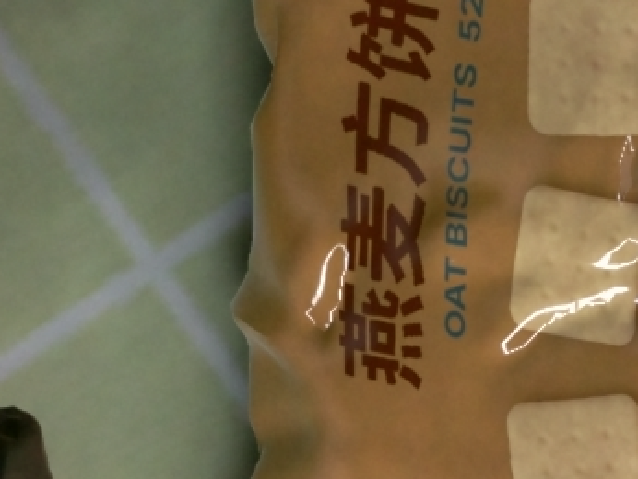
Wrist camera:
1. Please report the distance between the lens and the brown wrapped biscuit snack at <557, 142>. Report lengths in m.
0.157 m
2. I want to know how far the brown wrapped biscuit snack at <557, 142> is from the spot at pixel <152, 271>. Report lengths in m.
0.050 m
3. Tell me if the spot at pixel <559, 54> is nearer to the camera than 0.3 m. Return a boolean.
True
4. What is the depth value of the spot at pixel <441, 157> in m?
0.159 m
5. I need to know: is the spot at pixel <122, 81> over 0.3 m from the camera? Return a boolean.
False
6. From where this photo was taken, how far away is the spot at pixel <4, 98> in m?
0.175 m
